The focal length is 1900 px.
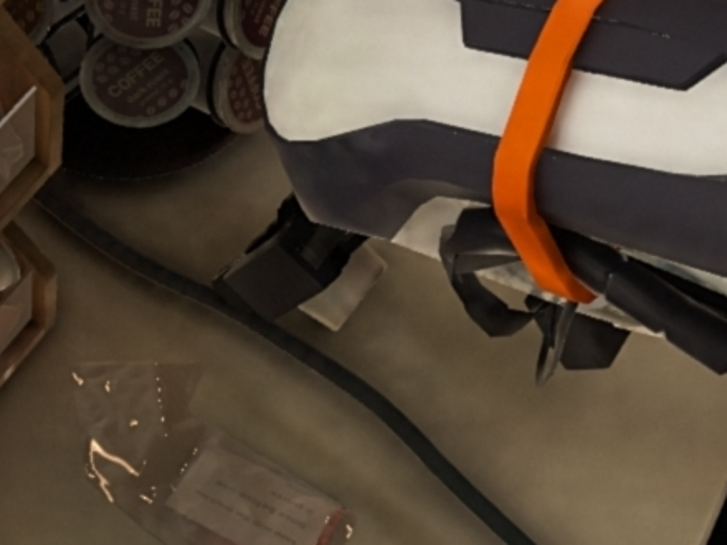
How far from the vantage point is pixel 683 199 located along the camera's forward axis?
404mm

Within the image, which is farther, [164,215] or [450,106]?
[164,215]

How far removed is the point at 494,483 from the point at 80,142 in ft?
0.792

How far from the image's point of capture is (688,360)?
2.880 feet

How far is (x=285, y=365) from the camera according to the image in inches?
33.22

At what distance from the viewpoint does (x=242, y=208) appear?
0.880m

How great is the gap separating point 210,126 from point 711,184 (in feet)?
1.653

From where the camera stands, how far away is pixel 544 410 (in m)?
0.853

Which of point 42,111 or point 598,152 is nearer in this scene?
point 598,152

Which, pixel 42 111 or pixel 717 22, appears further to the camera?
pixel 42 111

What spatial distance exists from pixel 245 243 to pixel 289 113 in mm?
340

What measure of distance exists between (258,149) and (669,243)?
1.653 feet

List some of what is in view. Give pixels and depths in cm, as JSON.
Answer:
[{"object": "small plastic bag", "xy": [175, 473], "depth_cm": 79.5}]

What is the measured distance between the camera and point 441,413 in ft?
2.770

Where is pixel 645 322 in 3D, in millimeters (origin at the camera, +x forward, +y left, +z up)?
(453, -67, -12)

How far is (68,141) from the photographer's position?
86.2 cm

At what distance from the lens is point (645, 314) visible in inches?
17.77

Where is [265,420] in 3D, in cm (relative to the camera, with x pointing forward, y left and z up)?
(82.9, 4.3, -6.4)
